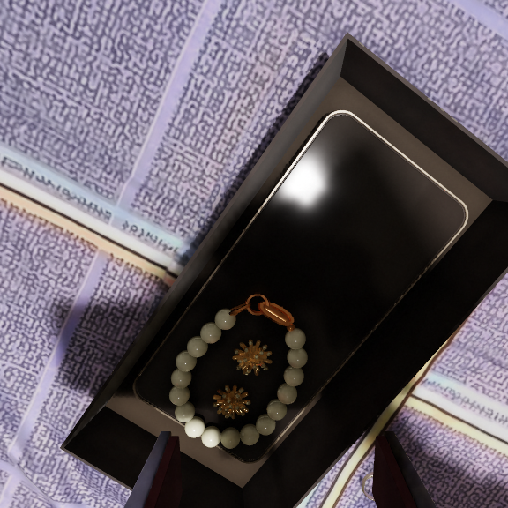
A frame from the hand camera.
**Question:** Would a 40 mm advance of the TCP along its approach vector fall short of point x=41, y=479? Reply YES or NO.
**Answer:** YES.

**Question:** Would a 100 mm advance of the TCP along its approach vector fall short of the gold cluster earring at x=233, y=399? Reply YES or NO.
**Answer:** NO.

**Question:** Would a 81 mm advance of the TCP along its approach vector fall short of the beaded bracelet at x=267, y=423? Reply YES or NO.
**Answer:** NO.

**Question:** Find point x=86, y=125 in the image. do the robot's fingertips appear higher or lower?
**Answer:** Lower.

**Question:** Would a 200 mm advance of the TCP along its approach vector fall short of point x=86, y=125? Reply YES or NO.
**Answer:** NO.

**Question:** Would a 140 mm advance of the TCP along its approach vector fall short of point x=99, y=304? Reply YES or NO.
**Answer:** NO.

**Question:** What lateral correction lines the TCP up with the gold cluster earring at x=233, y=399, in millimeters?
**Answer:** Left 20 mm.

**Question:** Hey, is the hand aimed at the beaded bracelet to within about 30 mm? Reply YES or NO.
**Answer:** YES.

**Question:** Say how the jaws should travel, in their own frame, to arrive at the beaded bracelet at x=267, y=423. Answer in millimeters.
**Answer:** Left 3 mm; down 17 mm; forward 45 mm.

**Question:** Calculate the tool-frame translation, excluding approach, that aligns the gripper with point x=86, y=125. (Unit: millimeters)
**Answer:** Left 84 mm; up 119 mm.

